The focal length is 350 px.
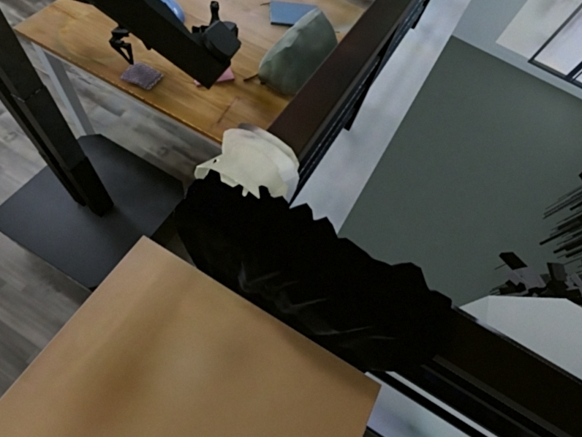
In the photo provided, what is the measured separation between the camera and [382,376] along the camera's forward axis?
124.7cm

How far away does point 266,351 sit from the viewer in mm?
900

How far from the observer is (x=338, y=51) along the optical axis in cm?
110.9

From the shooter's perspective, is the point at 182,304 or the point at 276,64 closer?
the point at 182,304

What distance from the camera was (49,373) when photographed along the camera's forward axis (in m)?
0.796

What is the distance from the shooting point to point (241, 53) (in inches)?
54.49

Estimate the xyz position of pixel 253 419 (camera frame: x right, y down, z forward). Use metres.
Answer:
(-0.089, 0.470, 0.828)

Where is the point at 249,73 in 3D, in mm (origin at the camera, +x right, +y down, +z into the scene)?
(-158, -549, 1341)

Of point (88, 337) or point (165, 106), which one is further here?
point (165, 106)

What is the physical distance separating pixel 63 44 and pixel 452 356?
1558 millimetres

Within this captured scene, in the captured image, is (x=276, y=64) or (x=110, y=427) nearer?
(x=110, y=427)

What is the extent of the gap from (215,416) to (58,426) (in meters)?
0.338

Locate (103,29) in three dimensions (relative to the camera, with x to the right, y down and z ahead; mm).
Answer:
(-712, -715, 1319)

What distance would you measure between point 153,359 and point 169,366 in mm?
42

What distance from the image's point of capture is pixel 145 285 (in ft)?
3.021

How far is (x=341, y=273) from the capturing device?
75.1 centimetres

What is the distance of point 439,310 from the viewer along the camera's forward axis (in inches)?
29.67

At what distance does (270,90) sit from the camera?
4.326ft

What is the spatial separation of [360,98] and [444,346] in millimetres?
1588

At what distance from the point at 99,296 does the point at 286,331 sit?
489 mm

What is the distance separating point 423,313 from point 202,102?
0.975 meters
